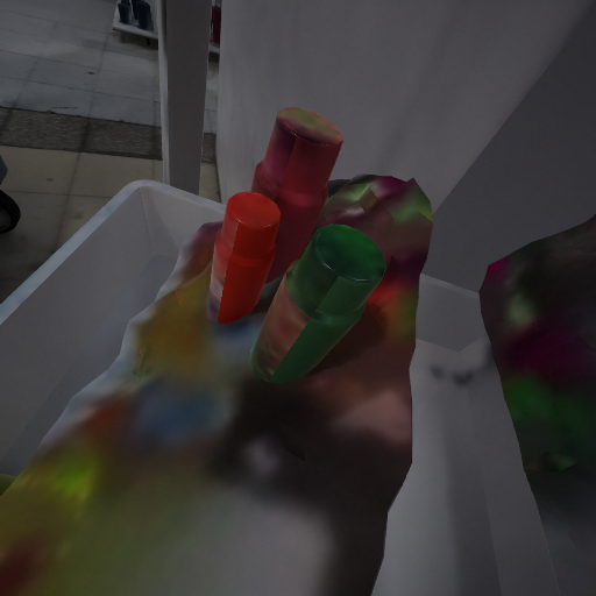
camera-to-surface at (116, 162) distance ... 1.32m
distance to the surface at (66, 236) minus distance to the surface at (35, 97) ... -0.41m
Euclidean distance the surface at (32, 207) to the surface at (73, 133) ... 0.52m
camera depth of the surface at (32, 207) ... 1.07m
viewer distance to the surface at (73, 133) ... 1.36m
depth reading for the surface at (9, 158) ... 1.17m
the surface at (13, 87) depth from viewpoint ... 1.44m
